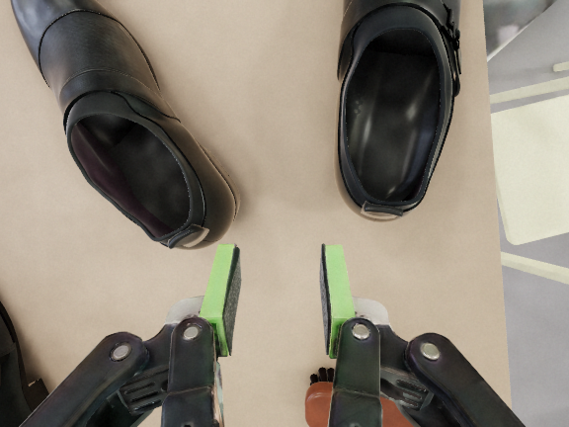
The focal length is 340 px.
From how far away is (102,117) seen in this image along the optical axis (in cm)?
31.2

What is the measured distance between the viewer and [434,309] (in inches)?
12.90

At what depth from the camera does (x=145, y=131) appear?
0.985 ft

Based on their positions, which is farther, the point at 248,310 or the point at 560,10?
the point at 560,10

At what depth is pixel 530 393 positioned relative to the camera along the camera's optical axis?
50.20 inches

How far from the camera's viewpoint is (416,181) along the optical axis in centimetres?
25.5

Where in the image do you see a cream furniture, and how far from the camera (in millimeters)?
(529,179), 794 millimeters

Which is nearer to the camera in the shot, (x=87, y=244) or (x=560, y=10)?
(x=87, y=244)

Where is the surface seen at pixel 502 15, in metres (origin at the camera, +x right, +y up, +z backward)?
(0.598, 0.543, -0.933)

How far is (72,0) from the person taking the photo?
269 mm

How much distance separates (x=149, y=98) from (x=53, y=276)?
255mm

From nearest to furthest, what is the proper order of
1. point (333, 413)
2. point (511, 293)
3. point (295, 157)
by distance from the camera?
point (333, 413), point (295, 157), point (511, 293)

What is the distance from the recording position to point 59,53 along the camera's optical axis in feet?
0.866

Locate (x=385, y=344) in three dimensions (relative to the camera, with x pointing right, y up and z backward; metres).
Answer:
(0.031, -0.040, -0.103)

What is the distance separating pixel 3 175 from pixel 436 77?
423mm

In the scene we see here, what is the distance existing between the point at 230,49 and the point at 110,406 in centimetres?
27.9

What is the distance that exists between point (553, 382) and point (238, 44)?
1602mm

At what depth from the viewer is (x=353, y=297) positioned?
0.119m
